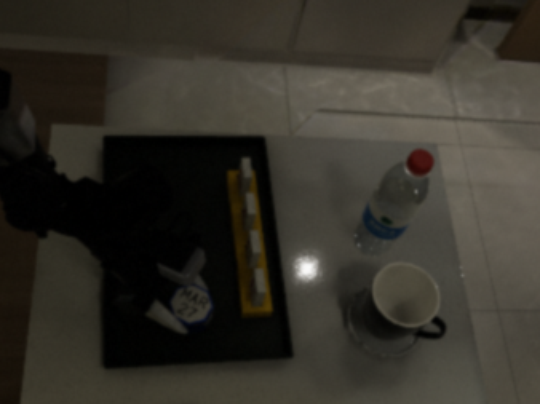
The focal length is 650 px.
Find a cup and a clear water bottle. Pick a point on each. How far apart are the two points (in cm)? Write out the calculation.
Cup: at (400, 310), depth ≈ 90.4 cm
Clear water bottle: at (371, 230), depth ≈ 88.7 cm
Gap in the image plane ≈ 11.8 cm
Depth gap = 90.4 - 88.7 = 1.7 cm
Distance = √(gap in the image plane² + depth gap²) = √(11.8² + 1.7²) = 11.9 cm
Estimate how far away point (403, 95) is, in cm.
223.9
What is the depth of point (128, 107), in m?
2.043
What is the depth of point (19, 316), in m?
1.700
